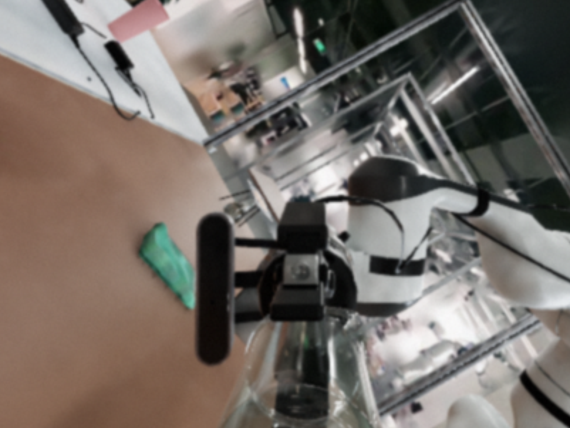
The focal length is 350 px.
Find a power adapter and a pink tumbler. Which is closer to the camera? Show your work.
Power adapter: pixel (57, 2), depth ≈ 72.5 cm
Pink tumbler: pixel (140, 24), depth ≈ 104.9 cm
Comparison: 72.5 < 104.9
Closer: power adapter
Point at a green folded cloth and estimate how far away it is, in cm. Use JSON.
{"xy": [161, 259], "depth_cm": 56.8}
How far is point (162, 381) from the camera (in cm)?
45.6
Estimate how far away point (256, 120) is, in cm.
138.1
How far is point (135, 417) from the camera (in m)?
0.387
